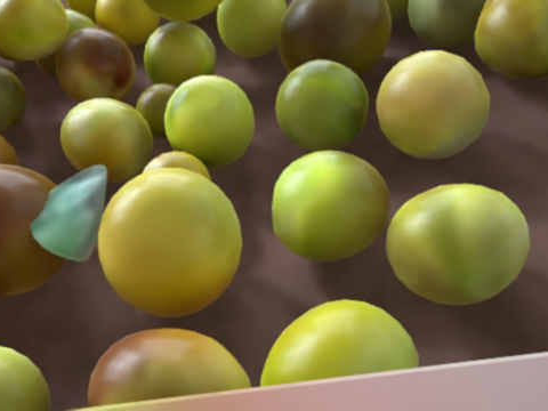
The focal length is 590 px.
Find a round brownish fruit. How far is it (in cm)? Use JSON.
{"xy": [82, 74], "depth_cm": 24.9}
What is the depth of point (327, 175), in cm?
16.5
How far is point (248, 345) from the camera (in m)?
0.173
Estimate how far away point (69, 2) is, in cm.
30.9
